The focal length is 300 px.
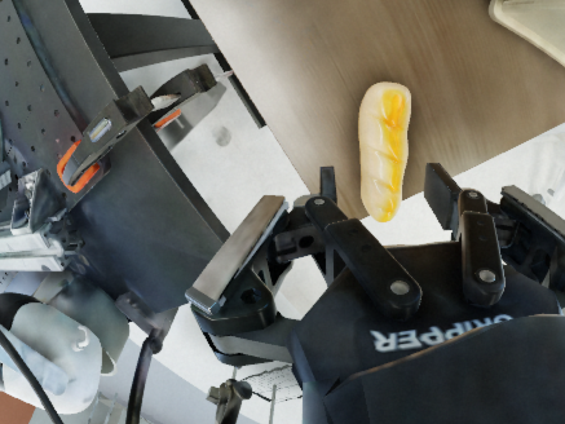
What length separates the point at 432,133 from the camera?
0.19 meters

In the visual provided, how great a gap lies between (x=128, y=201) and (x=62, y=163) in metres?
0.06

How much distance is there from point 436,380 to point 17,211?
311 millimetres

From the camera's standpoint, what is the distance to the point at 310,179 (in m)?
0.22

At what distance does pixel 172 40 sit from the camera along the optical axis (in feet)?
1.43

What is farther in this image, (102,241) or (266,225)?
(102,241)

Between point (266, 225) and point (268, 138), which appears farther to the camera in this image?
point (268, 138)

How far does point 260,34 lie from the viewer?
0.17 meters

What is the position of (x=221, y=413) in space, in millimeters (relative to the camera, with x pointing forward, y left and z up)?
(290, 76, -227)

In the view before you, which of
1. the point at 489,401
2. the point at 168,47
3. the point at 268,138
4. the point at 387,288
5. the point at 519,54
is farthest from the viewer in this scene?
the point at 268,138

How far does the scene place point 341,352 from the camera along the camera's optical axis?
64 millimetres

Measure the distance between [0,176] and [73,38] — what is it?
0.411ft

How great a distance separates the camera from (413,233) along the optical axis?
1.07 m

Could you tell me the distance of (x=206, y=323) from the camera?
0.08 meters

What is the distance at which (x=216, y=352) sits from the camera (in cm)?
8.6

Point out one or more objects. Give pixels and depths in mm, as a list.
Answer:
- bread loaf [379, 160]: 184 mm

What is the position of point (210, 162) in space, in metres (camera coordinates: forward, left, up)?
(1.018, 0.252, 0.169)

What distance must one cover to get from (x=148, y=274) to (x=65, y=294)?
0.338 ft
